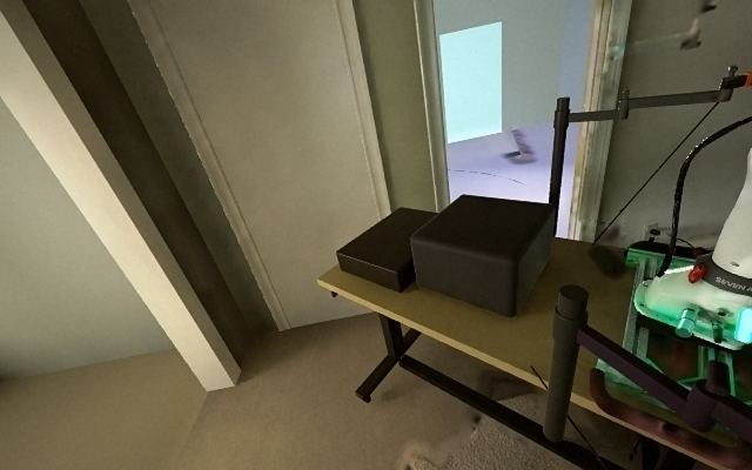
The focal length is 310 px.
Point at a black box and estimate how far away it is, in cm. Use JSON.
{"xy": [457, 242], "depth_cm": 84.6}
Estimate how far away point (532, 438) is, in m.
1.209
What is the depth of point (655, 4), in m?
1.457
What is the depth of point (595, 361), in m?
0.687
